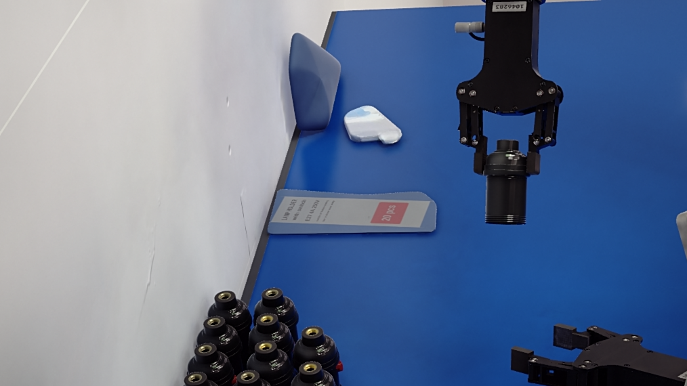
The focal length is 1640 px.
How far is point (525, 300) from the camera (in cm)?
157.1
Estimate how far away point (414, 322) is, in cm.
155.4
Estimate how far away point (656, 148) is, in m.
1.81
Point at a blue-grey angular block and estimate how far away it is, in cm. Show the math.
Location: (313, 78)
Opposite edges: (314, 42), (314, 130)
Size in the image = 130 - 42 = 88 px
Real size ≈ 10.4 cm
Depth = focal length * real size / size in the image = 1640 * 10.4 / 88 = 193.8 cm
